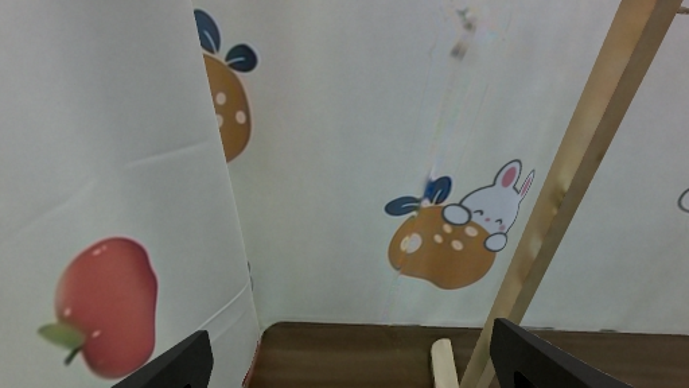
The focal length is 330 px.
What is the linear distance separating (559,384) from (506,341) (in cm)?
2.2

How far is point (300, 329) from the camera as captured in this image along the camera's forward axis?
511 millimetres

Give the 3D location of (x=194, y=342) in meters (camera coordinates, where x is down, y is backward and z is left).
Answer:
(0.042, -0.094, 0.043)

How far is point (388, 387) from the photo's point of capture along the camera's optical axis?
43.6 cm

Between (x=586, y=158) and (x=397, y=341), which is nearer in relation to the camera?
(x=586, y=158)

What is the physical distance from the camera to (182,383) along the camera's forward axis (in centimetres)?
8.7

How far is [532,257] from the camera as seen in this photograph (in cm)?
24.0

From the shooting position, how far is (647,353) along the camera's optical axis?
470 mm

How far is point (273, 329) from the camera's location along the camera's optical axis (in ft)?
1.679

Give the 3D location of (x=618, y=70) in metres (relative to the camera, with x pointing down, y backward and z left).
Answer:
(-0.065, -0.174, -0.144)

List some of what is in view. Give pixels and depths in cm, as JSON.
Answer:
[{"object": "wooden clothesline stand", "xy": [634, 34], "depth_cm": 16.6}]

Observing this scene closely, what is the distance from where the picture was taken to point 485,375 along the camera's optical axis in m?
0.309

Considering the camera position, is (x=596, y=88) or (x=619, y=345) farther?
(x=619, y=345)

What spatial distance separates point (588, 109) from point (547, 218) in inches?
2.91

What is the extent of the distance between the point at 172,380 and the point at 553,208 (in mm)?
231

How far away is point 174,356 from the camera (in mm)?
85

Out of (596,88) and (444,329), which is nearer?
(596,88)

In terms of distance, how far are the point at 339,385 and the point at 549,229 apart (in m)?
0.346
